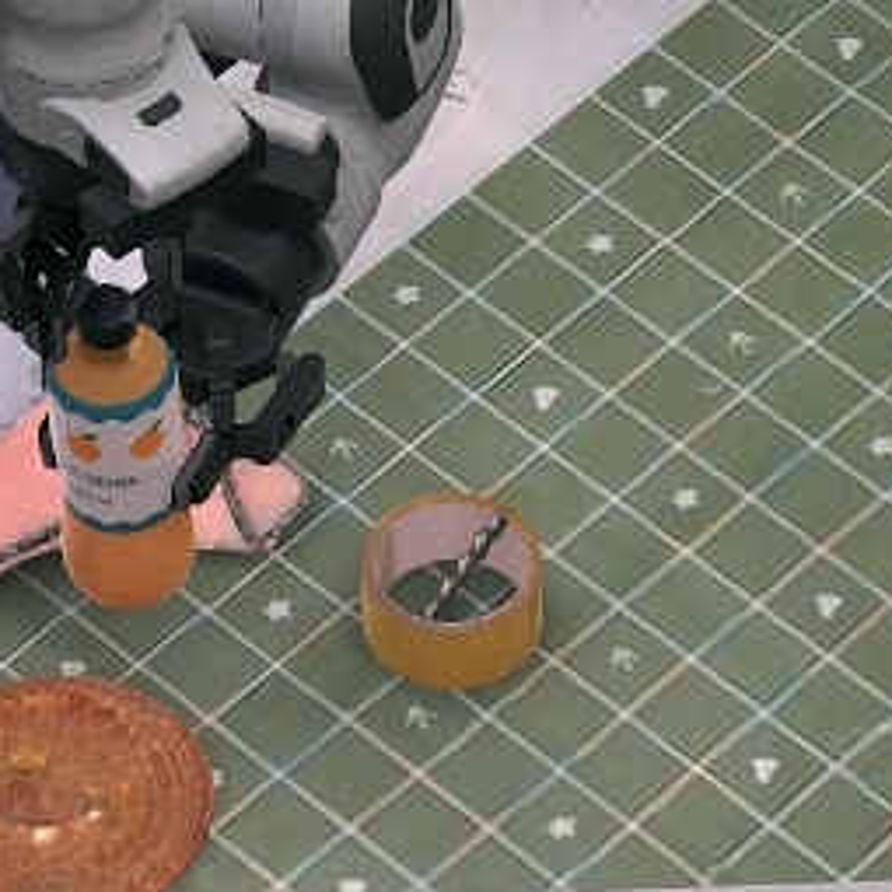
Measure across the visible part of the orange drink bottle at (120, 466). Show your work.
True size ≈ 6.0 cm
Edge pixels: (59, 473), (181, 461)
Size in pixels = √((181 - 59)² + (473 - 461)²) = 123 px
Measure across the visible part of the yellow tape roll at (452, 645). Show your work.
True size ≈ 10.1 cm
Edge pixels: (451, 494), (451, 689)
Size in pixels = 689 - 494 = 195 px
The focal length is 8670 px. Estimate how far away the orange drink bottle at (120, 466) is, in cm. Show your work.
Depth = focal length × true size / size in pixels = 8670 × 6.0 / 123 = 422.9 cm
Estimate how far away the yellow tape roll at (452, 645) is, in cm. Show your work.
Depth = focal length × true size / size in pixels = 8670 × 10.1 / 195 = 449.1 cm
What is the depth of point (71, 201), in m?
4.038
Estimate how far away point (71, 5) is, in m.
3.920
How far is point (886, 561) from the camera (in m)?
4.401
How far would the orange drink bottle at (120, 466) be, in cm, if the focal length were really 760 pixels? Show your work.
Depth = focal length × true size / size in pixels = 760 × 6.0 / 123 = 37.1 cm
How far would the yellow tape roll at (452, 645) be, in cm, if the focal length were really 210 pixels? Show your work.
Depth = focal length × true size / size in pixels = 210 × 10.1 / 195 = 10.9 cm
